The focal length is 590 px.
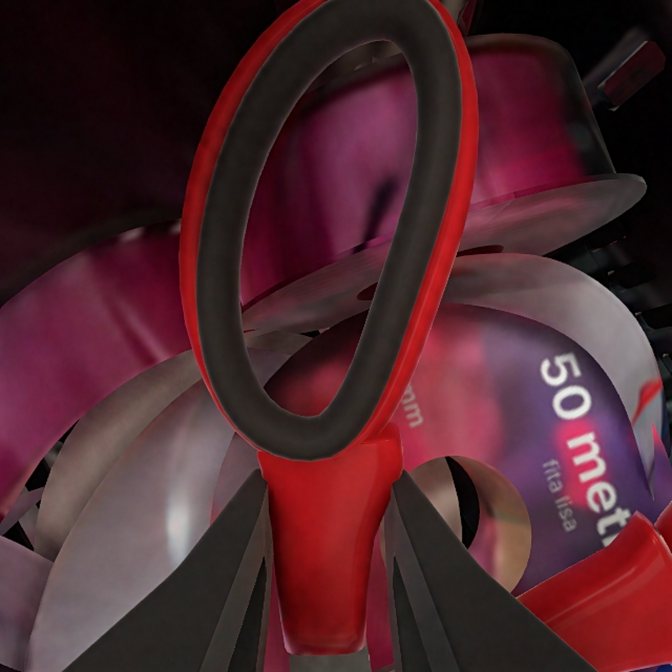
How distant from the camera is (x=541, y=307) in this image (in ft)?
0.42

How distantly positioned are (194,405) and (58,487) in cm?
5.0

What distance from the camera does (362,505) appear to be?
0.318 ft

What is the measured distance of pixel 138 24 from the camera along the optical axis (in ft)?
0.29

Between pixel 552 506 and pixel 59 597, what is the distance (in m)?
0.11

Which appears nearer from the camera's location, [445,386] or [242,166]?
[242,166]

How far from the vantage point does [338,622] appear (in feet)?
0.33

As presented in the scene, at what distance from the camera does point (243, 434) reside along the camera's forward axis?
9.5cm

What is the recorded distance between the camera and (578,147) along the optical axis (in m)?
0.11

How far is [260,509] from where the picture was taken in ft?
0.29

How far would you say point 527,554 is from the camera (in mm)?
130

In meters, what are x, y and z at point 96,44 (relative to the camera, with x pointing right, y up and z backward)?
(-0.035, 0.042, -0.086)

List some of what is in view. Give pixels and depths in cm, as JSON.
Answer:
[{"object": "red handled scissors", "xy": [327, 460], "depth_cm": 9.6}]

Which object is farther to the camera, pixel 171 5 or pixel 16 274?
pixel 16 274

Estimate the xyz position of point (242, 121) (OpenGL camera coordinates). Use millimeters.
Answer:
(-14, 32, -87)

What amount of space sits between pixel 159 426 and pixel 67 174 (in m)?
0.06

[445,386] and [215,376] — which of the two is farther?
[445,386]

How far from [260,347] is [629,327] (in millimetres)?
94
